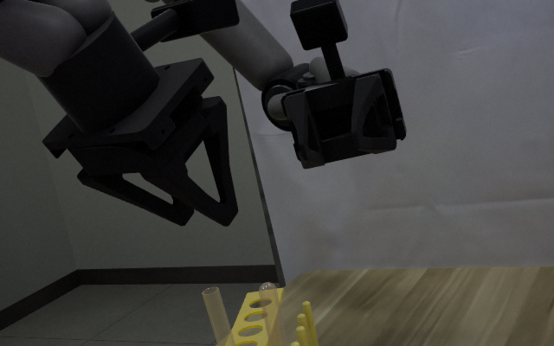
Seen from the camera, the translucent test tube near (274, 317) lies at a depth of 22.1 in.
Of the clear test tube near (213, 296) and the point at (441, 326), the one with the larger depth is the point at (441, 326).
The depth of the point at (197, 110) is 18.2 in.
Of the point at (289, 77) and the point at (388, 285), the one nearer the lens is the point at (289, 77).
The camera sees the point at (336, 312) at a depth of 35.6 in.
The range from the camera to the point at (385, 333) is 32.3 in.
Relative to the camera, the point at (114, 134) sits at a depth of 16.5 in.
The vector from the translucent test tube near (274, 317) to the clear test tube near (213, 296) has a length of 2.2 in.
